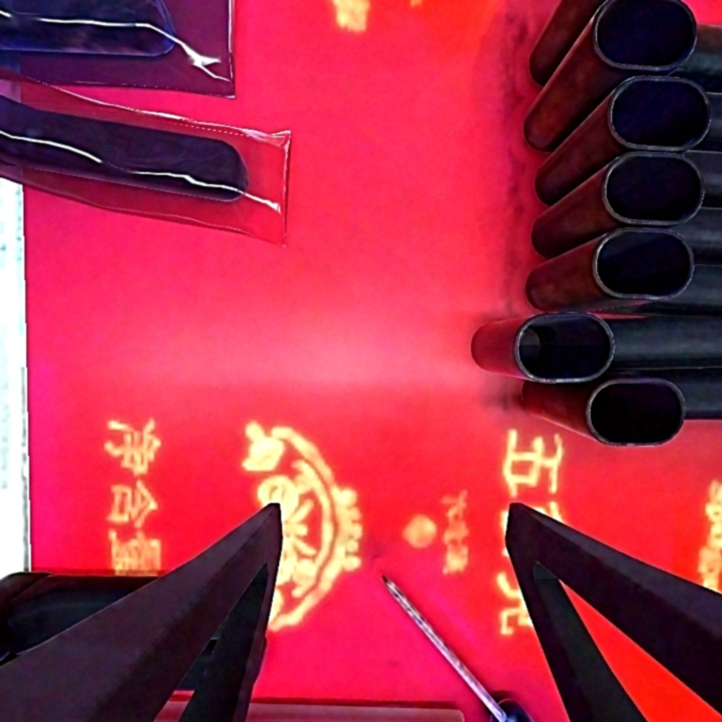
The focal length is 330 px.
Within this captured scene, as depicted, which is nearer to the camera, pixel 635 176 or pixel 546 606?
pixel 546 606

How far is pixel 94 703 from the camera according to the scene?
0.031m

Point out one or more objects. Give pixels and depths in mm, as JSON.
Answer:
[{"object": "screwdriver", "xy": [501, 714], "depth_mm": 155}]

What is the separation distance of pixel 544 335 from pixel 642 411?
0.044 metres

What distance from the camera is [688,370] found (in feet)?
0.471

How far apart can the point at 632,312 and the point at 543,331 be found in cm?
3.9

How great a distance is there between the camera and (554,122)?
13.3 centimetres

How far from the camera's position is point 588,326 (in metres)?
0.115

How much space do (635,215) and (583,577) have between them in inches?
5.42

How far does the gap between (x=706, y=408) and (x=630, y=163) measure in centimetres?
10.8

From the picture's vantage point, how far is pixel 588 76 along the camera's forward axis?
11.1 centimetres

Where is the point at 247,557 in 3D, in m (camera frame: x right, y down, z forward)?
(-0.023, 0.040, 0.066)

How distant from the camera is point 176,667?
0.043 m

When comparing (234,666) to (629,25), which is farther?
(629,25)

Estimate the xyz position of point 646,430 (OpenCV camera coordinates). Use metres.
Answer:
(0.103, 0.025, 0.118)

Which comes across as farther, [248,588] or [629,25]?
[629,25]

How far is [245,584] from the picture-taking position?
0.066 m

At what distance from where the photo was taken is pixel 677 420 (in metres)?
0.110
